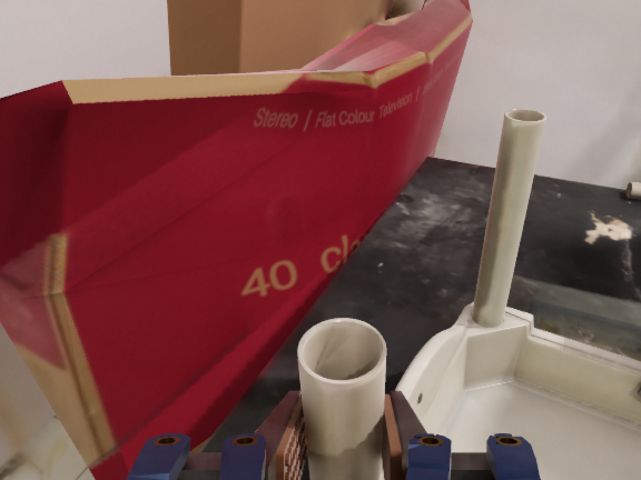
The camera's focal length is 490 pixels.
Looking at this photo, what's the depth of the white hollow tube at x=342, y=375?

0.170 meters.

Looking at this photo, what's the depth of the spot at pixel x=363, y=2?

1.007 meters.

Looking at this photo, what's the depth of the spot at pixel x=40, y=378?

0.628 meters.

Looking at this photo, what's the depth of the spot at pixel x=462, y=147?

1.319 meters.

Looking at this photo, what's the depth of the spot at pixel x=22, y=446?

0.941 meters.

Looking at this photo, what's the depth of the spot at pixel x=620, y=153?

1.159 meters.

